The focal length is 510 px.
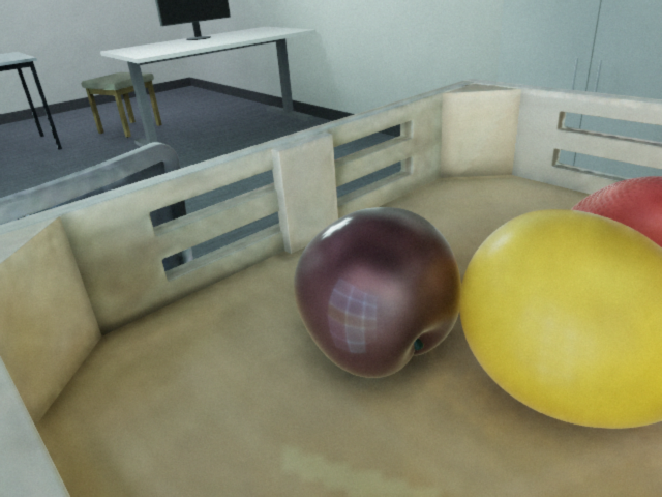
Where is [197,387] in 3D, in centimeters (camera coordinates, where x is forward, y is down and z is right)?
(16.4, 4.4, -4.3)

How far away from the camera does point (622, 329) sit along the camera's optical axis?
0.364 feet

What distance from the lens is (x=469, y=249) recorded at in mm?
229

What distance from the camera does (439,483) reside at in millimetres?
128

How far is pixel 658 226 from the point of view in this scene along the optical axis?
6.33 inches

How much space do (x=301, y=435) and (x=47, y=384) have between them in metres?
0.082

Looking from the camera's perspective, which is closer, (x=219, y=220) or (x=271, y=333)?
(x=271, y=333)

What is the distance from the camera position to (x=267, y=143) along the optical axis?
221 millimetres

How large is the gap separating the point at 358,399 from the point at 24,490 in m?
0.095

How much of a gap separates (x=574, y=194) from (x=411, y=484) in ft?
0.656

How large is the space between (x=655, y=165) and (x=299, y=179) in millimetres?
168

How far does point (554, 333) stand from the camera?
0.115 meters

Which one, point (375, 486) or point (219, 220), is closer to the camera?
point (375, 486)

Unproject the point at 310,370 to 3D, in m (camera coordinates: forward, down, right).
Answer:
(0.167, 0.040, -0.007)

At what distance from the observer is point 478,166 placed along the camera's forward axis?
0.300 m

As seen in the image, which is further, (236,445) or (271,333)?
(271,333)

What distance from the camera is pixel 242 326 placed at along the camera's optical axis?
0.625 ft
